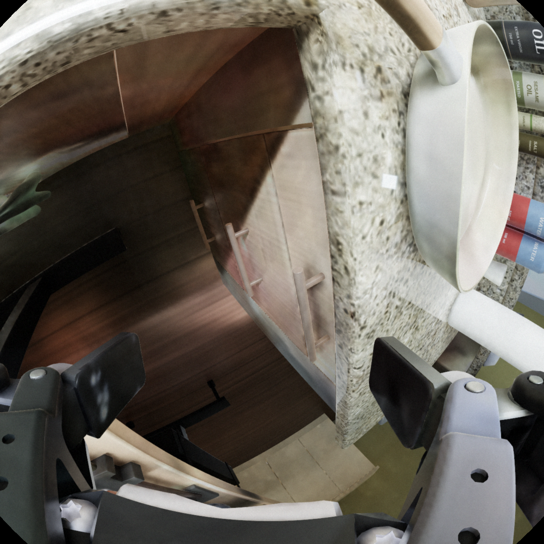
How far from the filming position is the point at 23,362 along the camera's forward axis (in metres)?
0.715

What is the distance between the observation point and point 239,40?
6.84 inches

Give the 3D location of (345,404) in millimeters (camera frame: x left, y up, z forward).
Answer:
(-104, -189, 314)

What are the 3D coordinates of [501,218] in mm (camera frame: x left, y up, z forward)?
(-333, 77, 253)

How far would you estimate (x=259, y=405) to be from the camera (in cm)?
169.6

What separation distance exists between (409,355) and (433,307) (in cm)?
32.9

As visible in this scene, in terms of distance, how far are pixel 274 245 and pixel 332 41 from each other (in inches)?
11.63

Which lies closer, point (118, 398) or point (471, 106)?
point (118, 398)

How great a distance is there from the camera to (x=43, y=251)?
667mm

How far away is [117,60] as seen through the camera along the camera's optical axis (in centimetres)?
12.8

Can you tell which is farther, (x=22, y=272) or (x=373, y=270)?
(x=22, y=272)

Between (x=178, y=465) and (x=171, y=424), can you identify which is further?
(x=171, y=424)

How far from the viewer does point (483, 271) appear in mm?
241

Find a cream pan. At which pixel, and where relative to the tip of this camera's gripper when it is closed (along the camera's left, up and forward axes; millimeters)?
(450, 180), offset (-115, 87, 24)

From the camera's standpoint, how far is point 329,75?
0.113 metres

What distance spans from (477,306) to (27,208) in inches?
33.79

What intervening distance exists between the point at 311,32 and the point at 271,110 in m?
0.126

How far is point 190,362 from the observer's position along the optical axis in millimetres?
1217

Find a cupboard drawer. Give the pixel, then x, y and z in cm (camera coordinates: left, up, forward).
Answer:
[223,252], at (14.4, 5.7, 73.4)
